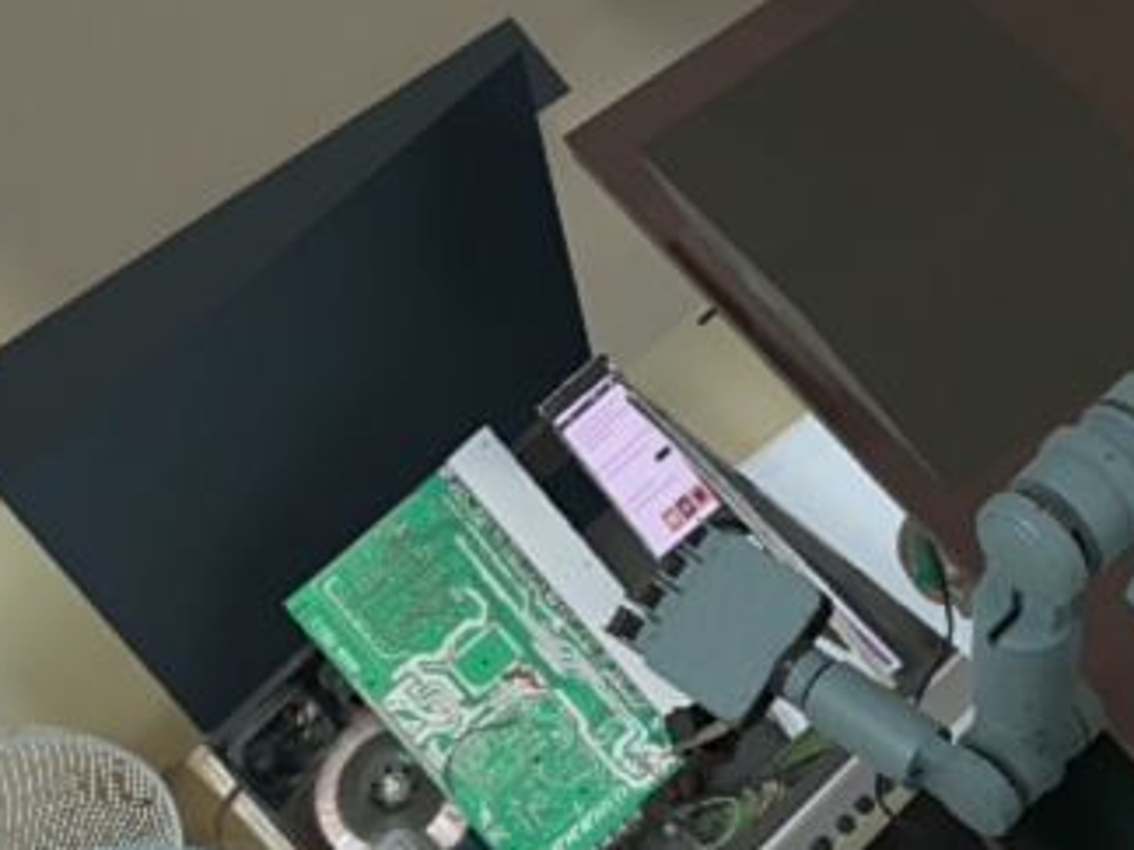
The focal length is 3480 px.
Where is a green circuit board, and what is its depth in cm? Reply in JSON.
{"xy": [435, 603], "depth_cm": 262.6}
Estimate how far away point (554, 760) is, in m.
2.612
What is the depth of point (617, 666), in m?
2.621
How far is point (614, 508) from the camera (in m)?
2.762
